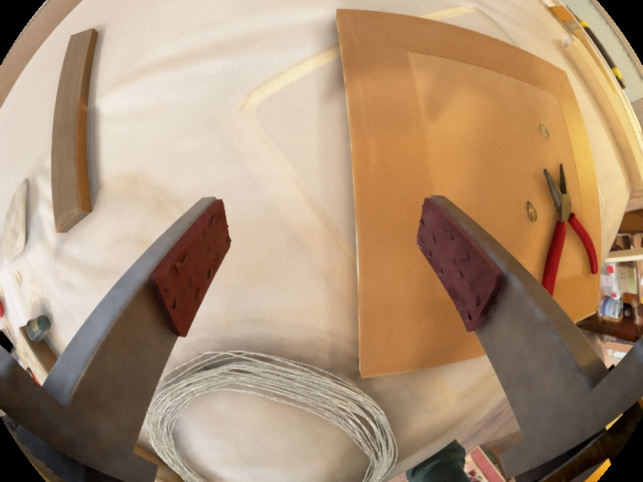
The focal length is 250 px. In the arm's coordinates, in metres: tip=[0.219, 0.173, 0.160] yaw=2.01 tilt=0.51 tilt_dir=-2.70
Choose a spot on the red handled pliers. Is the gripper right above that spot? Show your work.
Red handled pliers: at (552, 253)
Spot straight below the gripper: (321, 229)
Error right in the picture ≈ 0.175 m
Error up in the picture ≈ -0.017 m
Picture right, in the arm's axes = (cos(yaw), sin(yaw)) = (cos(2.01), sin(2.01)) = (-0.425, 0.905)
Picture up, in the arm's axes = (-sin(yaw), cos(yaw)) = (-0.905, -0.425)
Move = error right × picture right + error up × picture up = 0.175 × (-0.425, 0.905) + (-0.017) × (-0.905, -0.425) = (-0.059, 0.166) m
Target = tip + move = (0.219, 0.173) + (-0.059, 0.166) = (0.160, 0.339) m
Length of the move = √((-0.059)² + 0.166²) = 0.176 m
Lined up (within 0.02 m)? 0.176 ≥ 0.02, so no
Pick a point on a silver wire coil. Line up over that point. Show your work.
Silver wire coil: at (249, 376)
Spot straight below the gripper: (321, 229)
Error right in the picture ≈ -0.046 m
Error up in the picture ≈ -0.092 m
Picture right, in the arm's axes = (cos(yaw), sin(yaw)) = (cos(2.01), sin(2.01)) = (-0.425, 0.905)
Picture up, in the arm's axes = (-sin(yaw), cos(yaw)) = (-0.905, -0.425)
Move = error right × picture right + error up × picture up = -0.046 × (-0.425, 0.905) + (-0.092) × (-0.905, -0.425) = (0.103, -0.003) m
Target = tip + move = (0.219, 0.173) + (0.103, -0.003) = (0.322, 0.170) m
Length of the move = √(0.103² + (-0.003)²) = 0.103 m
Lined up to begin with (within 0.02 m)? 0.103 ≥ 0.02, so no
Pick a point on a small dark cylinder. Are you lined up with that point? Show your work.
Small dark cylinder: at (47, 322)
Spot straight below the gripper: (321, 229)
Error right in the picture ≈ -0.289 m
Error up in the picture ≈ -0.092 m
Picture right, in the arm's axes = (cos(yaw), sin(yaw)) = (cos(2.01), sin(2.01)) = (-0.425, 0.905)
Picture up, in the arm's axes = (-sin(yaw), cos(yaw)) = (-0.905, -0.425)
Move = error right × picture right + error up × picture up = -0.289 × (-0.425, 0.905) + (-0.092) × (-0.905, -0.425) = (0.206, -0.222) m
Target = tip + move = (0.219, 0.173) + (0.206, -0.222) = (0.425, -0.049) m
Length of the move = √(0.206² + (-0.222)²) = 0.303 m
Lined up (within 0.02 m)? 0.303 ≥ 0.02, so no
